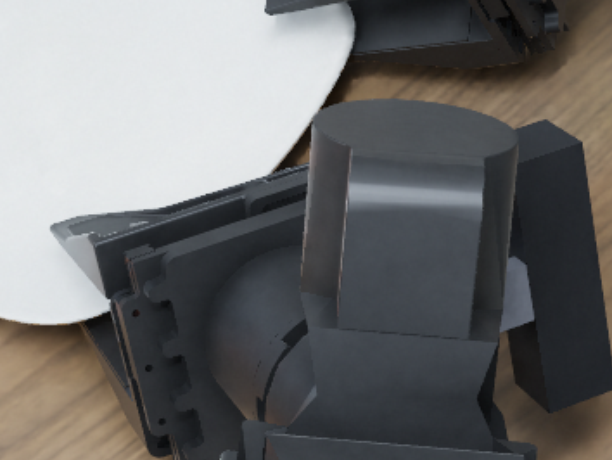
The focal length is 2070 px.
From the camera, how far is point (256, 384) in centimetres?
61.6

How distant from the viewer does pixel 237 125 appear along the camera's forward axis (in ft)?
2.606

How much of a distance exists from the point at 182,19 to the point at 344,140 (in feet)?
0.962

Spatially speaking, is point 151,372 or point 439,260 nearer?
point 439,260

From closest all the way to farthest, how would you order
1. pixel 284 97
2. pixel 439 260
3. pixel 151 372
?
pixel 439 260 → pixel 151 372 → pixel 284 97

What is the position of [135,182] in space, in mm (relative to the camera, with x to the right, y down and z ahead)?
(-64, -18, 780)

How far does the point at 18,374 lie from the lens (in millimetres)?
734

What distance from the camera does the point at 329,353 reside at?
54.4cm

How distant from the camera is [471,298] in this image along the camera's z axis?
0.539 metres

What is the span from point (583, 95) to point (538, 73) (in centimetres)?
2.1

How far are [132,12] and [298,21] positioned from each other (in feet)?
0.228

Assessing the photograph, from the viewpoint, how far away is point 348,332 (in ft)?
1.780

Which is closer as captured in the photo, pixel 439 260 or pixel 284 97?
pixel 439 260

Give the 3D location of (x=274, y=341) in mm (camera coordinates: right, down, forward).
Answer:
(-10, 33, 615)

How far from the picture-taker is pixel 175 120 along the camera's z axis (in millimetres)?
801

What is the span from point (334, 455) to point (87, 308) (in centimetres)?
21.9

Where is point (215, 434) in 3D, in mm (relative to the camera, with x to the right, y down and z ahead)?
(-29, 67, 672)

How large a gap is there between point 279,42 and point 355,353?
0.958ft

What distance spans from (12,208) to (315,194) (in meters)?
0.235

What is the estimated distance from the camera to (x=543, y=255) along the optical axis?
65.7 cm

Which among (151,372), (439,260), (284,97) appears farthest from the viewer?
(284,97)

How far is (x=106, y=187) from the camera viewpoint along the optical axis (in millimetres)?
779
